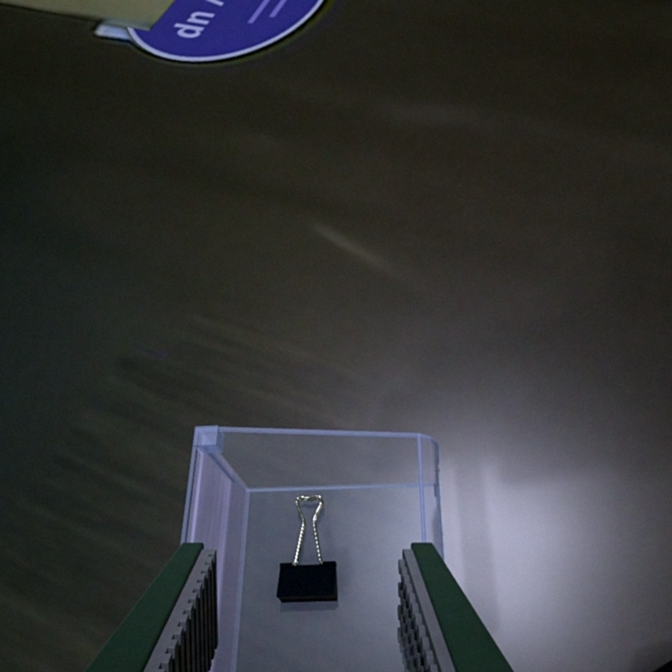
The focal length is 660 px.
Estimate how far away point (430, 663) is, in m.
0.103
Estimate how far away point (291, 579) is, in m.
0.218
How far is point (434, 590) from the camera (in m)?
0.120
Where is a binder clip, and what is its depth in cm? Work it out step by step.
Location: (304, 584)
Endpoints: (304, 495), (307, 602)
Apparent span = √((307 − 304)² + (602 − 495)²) = 107 px
Physical span ≈ 3.7 cm
Distance from the camera = focal length × physical span ÷ apparent span = 660 × 3.7 ÷ 107 = 22.8 cm
